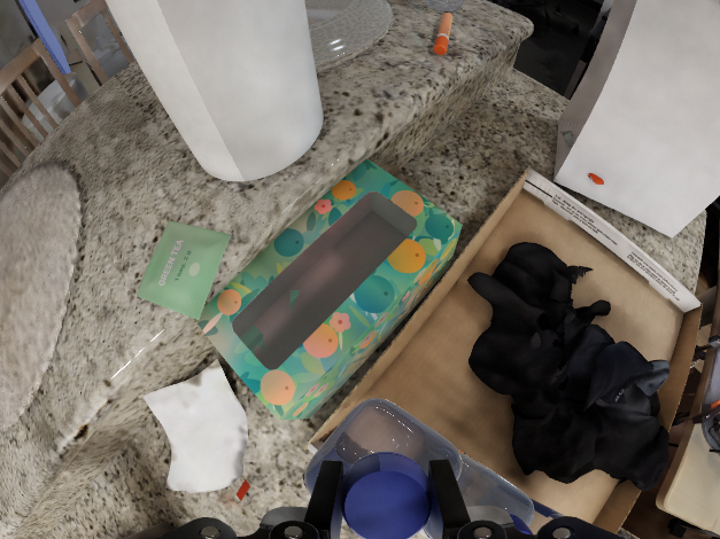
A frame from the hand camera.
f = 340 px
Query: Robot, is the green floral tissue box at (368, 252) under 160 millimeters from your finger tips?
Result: no
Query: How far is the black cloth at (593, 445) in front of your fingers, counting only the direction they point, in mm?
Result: 150 millimeters
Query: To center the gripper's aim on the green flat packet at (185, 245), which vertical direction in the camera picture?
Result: up
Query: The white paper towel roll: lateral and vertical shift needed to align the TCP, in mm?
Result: left by 107 millimeters, up by 213 millimeters
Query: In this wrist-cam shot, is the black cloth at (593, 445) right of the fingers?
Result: yes
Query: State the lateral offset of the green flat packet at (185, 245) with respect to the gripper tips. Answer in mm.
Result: left by 170 millimeters
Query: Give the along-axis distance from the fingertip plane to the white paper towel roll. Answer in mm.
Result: 31 millimeters
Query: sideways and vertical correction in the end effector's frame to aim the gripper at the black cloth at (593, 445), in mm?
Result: right by 201 millimeters, down by 93 millimeters
